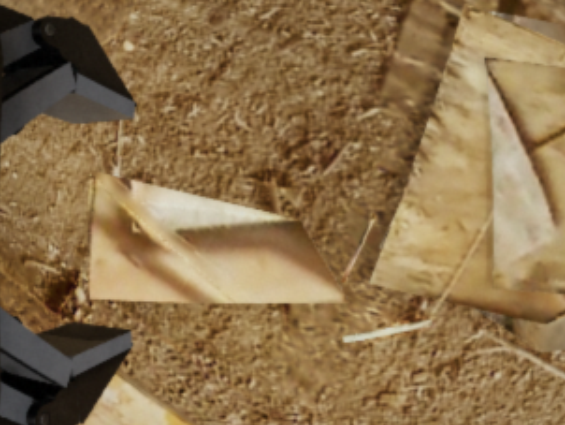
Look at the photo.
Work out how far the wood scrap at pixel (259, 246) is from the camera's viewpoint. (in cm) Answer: 20.9
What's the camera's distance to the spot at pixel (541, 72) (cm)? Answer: 18.3
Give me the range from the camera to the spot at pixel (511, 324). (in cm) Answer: 18.9
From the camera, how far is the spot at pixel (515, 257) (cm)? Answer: 18.4
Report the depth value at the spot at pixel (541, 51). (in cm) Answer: 18.6
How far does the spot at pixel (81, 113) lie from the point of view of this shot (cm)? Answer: 14.1
